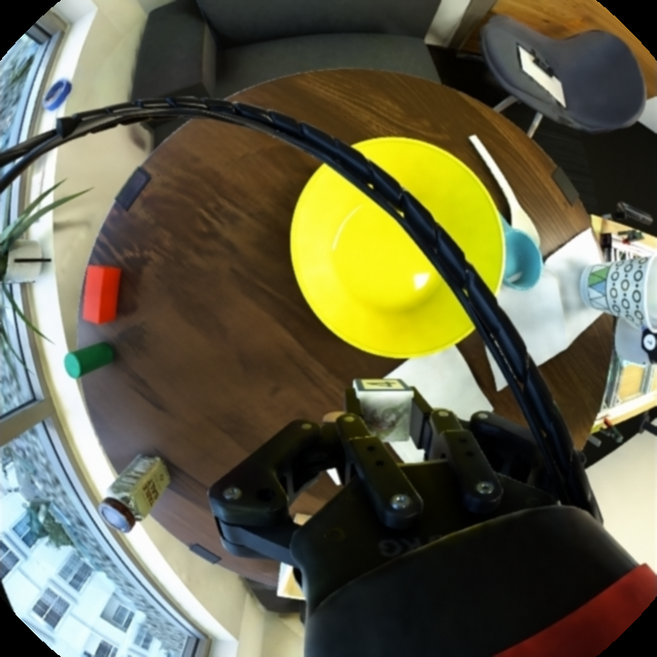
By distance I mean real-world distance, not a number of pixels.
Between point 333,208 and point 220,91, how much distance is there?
3.413ft

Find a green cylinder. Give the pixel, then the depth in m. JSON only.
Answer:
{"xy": [81, 365], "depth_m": 0.225}

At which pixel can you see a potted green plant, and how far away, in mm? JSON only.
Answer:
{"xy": [15, 266], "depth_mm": 341}

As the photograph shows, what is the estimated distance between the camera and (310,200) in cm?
20.7

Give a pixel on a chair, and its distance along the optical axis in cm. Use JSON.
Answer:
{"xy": [505, 64], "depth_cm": 70.4}

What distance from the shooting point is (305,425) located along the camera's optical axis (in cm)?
11.5

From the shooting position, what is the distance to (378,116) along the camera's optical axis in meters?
0.25

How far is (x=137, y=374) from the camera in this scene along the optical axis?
0.29 m

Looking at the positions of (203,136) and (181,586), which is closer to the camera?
(203,136)

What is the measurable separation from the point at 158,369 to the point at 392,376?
25.6cm

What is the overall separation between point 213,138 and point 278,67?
0.95 metres

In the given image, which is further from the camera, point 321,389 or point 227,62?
point 227,62

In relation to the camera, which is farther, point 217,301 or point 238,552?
point 217,301

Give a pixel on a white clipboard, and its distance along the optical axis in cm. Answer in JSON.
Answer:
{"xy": [544, 79], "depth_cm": 69.7}

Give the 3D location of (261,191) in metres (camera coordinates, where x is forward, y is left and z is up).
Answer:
(0.260, 0.066, 0.134)

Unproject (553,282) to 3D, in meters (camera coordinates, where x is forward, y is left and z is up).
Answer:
(0.263, -0.258, 0.052)

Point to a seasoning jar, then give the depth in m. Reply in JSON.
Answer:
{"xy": [140, 487], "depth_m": 0.243}

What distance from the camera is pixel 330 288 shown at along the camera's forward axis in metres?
0.24

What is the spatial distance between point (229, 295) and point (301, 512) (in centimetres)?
28.0

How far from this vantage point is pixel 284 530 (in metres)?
0.07

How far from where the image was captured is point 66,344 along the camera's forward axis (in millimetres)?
480

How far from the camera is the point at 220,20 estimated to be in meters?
0.58
